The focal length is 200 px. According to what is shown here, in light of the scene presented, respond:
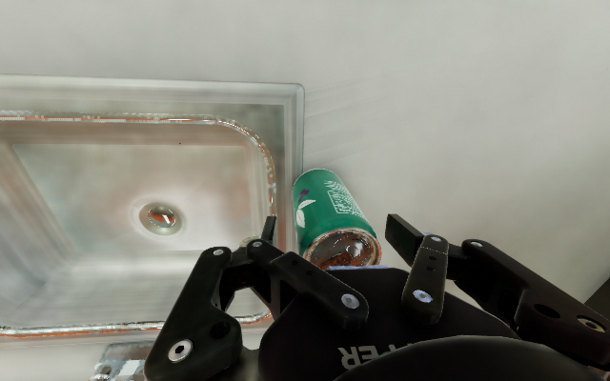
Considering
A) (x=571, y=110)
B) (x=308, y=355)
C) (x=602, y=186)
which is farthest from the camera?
(x=602, y=186)

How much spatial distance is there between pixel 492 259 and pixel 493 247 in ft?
0.043

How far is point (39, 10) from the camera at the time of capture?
147 mm

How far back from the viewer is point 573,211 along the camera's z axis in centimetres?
27.0

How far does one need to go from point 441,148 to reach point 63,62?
344 millimetres

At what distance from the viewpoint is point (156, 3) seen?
0.490ft

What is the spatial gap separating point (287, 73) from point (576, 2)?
0.244 meters

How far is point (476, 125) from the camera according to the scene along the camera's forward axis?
208mm

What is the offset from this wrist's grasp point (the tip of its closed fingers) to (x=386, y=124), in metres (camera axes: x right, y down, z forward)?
(0.060, -0.089, 0.031)

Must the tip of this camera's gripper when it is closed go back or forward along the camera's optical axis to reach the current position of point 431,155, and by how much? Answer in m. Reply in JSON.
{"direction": "forward", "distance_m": 0.050}

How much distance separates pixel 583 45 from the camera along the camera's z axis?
0.598ft

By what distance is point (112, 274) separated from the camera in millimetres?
379

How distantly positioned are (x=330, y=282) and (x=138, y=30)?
0.222 metres

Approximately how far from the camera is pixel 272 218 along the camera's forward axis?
0.474ft

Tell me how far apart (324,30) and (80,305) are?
0.526 m

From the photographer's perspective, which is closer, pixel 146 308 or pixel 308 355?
pixel 308 355

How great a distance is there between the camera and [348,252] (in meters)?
0.133

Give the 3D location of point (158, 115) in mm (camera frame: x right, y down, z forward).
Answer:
(-130, -66, 181)

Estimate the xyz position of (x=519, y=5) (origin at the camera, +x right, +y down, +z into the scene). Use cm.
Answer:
(17.4, -15.0, 16.6)

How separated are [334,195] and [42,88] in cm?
25.0

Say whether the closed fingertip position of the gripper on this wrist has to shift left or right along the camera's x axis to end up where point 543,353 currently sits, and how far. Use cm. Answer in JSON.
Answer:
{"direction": "right", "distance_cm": 2.0}

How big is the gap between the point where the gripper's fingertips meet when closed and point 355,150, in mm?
83

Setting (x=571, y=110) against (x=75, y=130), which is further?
(x=75, y=130)

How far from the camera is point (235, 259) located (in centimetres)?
10.3

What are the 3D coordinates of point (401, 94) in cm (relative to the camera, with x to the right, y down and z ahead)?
(9.0, -8.9, 19.0)

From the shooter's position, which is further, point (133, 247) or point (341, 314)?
point (133, 247)

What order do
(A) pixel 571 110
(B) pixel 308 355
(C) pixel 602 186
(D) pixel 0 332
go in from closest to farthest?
(B) pixel 308 355 → (A) pixel 571 110 → (C) pixel 602 186 → (D) pixel 0 332
